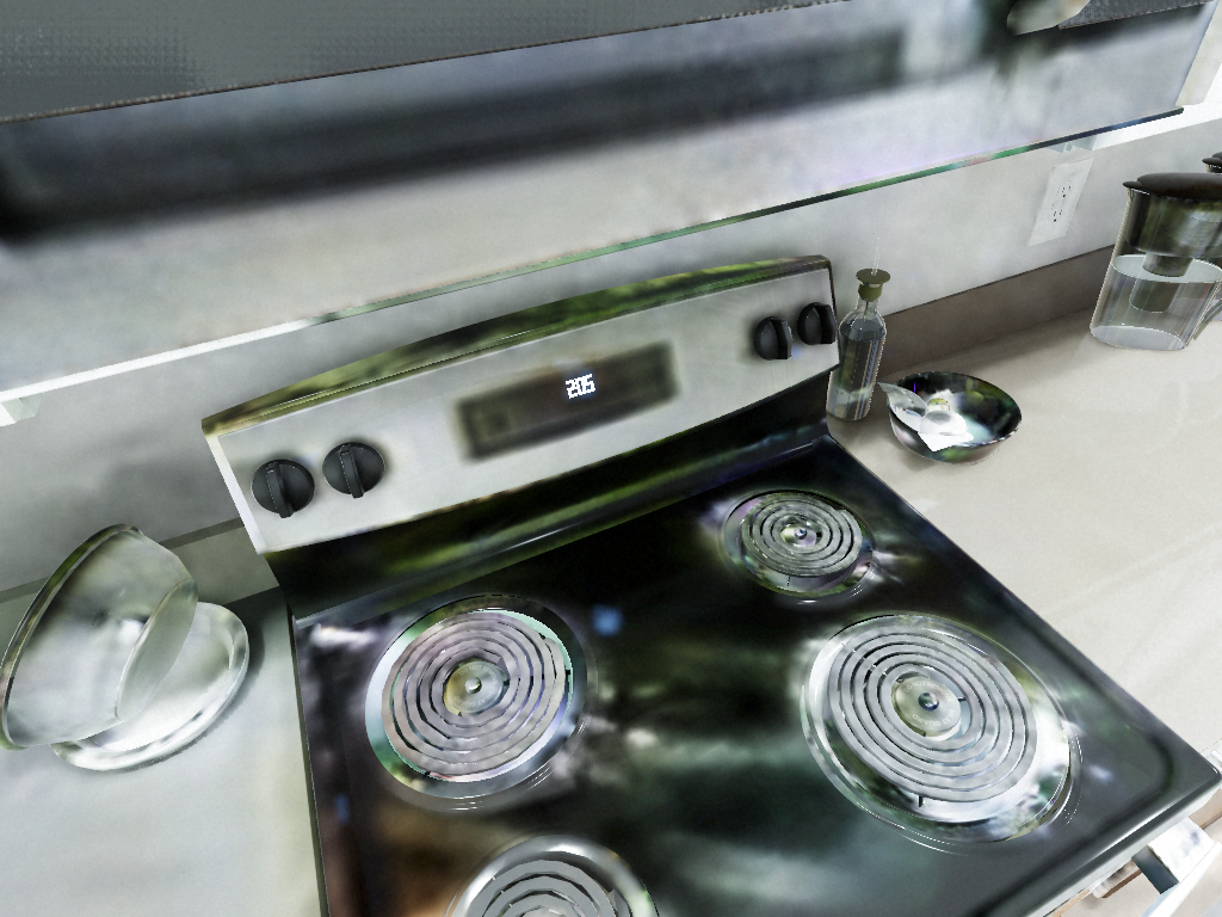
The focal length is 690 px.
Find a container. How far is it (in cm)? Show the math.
Pixel: (857, 387)
Opposite edges: (844, 420), (879, 246)
Size in the image = √((879 - 844)² + (420 - 246)²) = 177 px
Actual size ≈ 25.8 cm
Distance = focal length × actual size / size in the image = 690 × 25.8 / 177 = 100.6 cm
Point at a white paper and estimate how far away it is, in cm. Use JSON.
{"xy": [940, 428], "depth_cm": 94.1}
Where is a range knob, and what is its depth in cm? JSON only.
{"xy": [812, 322], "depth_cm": 86.7}
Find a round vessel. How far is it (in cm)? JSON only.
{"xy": [134, 583], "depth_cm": 63.4}
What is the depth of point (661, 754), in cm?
66.9
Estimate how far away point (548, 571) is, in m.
0.852
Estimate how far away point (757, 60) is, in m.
0.345
